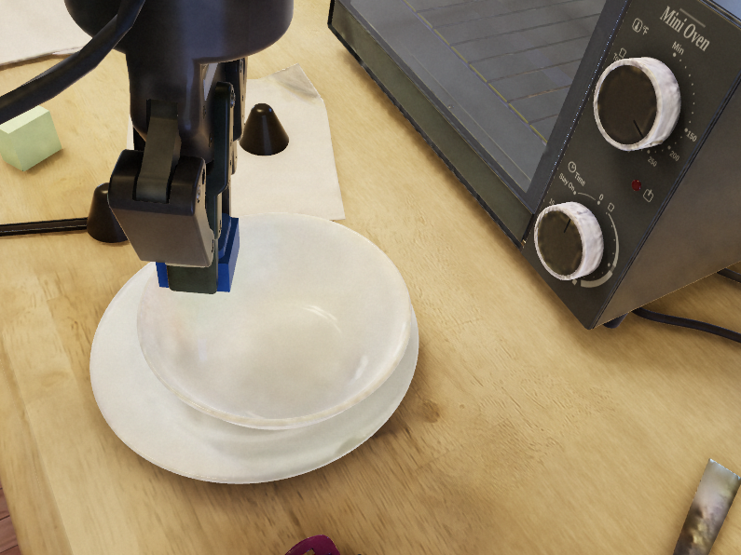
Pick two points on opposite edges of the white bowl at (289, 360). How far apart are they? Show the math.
True size ≈ 13.6 cm
Opposite edges: (168, 390), (386, 255)
Apparent size = √((386 − 168)² + (390 − 255)²) = 256 px
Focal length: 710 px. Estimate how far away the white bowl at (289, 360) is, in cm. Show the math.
Depth = focal length × true size / apparent size = 710 × 13.6 / 256 = 37.7 cm
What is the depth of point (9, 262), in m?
0.422
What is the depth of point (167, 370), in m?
0.339
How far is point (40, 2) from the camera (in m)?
0.608
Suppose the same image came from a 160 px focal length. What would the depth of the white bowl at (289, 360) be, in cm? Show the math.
Depth = focal length × true size / apparent size = 160 × 13.6 / 256 = 8.5 cm
